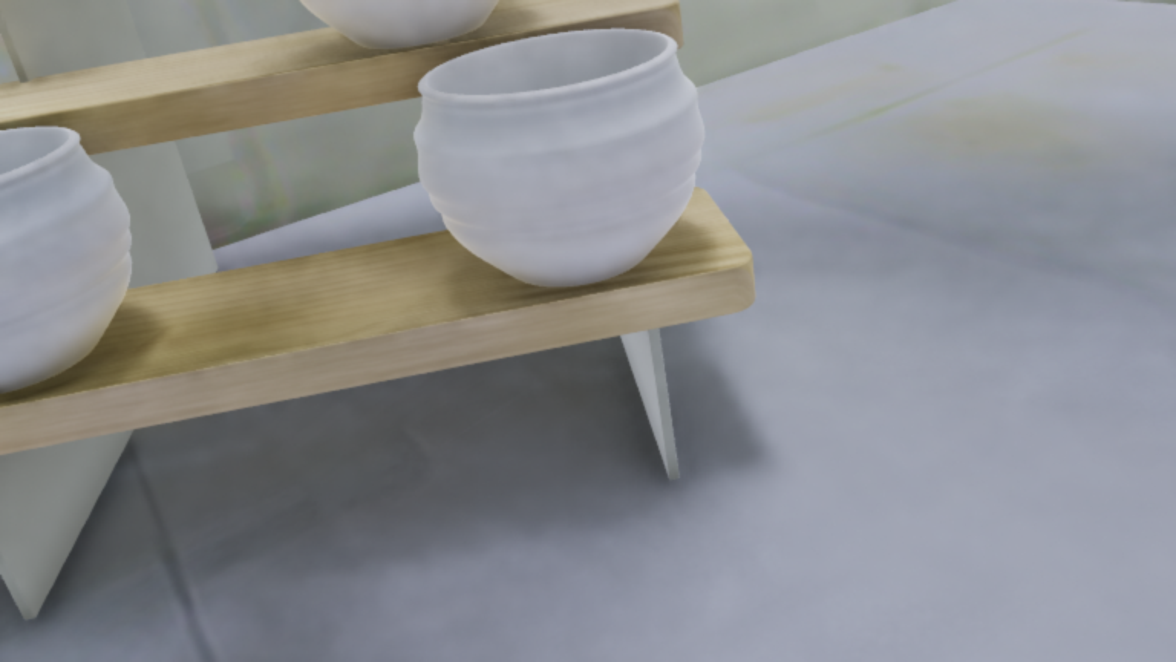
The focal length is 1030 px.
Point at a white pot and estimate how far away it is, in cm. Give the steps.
Location: (535, 192)
Opposite edges: (421, 183), (704, 136)
Apparent size = sqrt((704 - 421)**2 + (183 - 136)**2) = 287 px
Physical size ~ 5.8 cm
Depth = focal length * physical size / apparent size = 1030 * 5.8 / 287 = 20.8 cm
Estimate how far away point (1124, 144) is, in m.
0.376
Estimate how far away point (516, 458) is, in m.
0.258
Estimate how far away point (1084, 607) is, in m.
0.185
